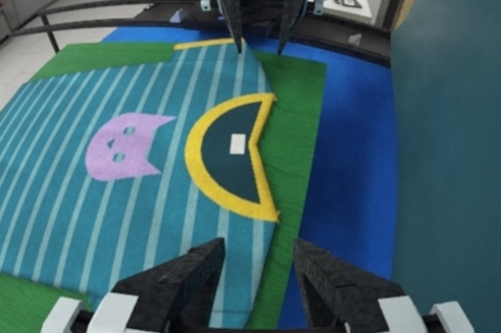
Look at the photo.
end effector lateral offset to the green board seen at x=295, y=142	3.3 centimeters right.
lateral gap from the fingertips to point x=442, y=135	21.8 centimeters right.
Image vertical correction to aim the jaws at point x=412, y=244	Down.
tool tip to the green board seen at x=295, y=142 along axis	12.4 centimeters.
